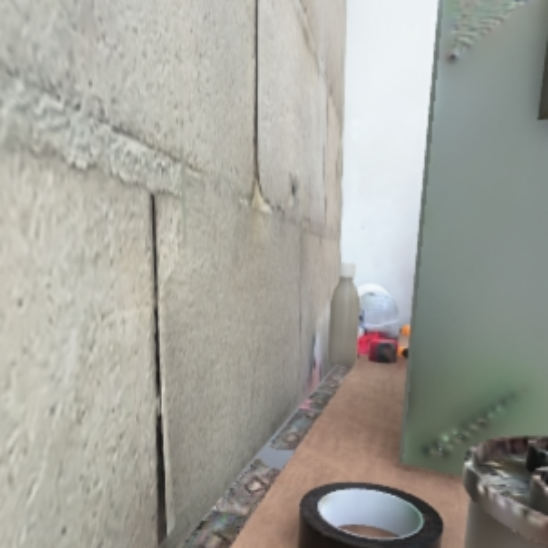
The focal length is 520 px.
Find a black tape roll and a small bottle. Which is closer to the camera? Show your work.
Black tape roll: at (421, 538), depth ≈ 20.7 cm
Small bottle: at (338, 354), depth ≈ 62.5 cm
Comparison: 20.7 < 62.5
Closer: black tape roll
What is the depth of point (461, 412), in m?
0.30
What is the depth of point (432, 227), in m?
0.29
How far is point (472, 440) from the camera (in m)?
0.30
